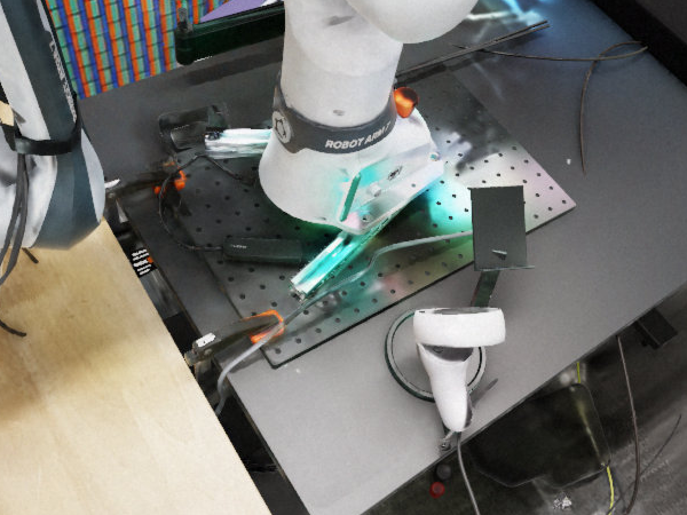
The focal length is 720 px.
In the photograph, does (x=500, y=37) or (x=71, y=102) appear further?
(x=500, y=37)

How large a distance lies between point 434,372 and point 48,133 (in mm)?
405

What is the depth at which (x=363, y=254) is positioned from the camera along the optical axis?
2.783 ft

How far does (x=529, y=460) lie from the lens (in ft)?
4.824

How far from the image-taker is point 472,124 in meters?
0.991

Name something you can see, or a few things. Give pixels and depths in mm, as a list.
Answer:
- hand controller (442, 363): 690 mm
- slim dark box (266, 250): 817 mm

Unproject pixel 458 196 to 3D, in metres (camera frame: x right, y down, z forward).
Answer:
(0.146, -0.078, 0.918)

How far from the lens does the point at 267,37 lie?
96.4cm

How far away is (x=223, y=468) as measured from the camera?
71.2 cm

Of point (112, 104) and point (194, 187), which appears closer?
point (194, 187)

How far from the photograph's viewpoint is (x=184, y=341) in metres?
1.474

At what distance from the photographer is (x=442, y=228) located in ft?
2.907

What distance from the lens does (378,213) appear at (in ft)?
2.701

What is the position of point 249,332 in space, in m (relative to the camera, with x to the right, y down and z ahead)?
(-0.098, 0.078, 0.751)

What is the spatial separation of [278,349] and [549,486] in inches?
38.33

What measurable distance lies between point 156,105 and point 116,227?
175mm

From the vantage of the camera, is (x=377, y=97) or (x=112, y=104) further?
(x=112, y=104)

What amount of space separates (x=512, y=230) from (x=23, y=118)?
19.18 inches
